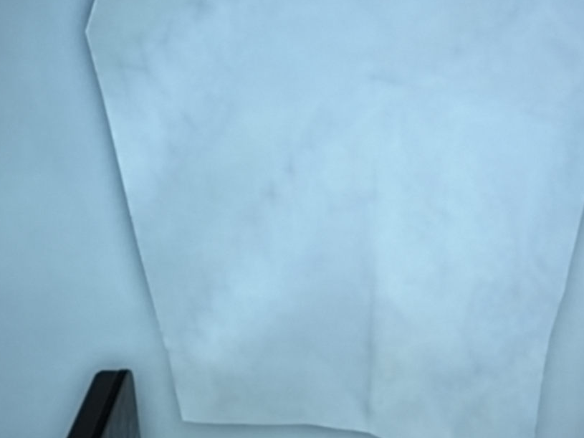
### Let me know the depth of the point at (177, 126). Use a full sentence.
The estimated depth of the point at (177, 126) from the camera is 15.2 cm.

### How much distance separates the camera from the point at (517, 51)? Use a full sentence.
Along the camera's viewing axis, the point at (517, 51) is 15.9 cm out.

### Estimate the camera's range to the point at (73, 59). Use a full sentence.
From the lens, the point at (73, 59) is about 15.1 cm away.

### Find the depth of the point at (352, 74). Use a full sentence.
Seen from the camera, the point at (352, 74) lies at a depth of 15.7 cm.

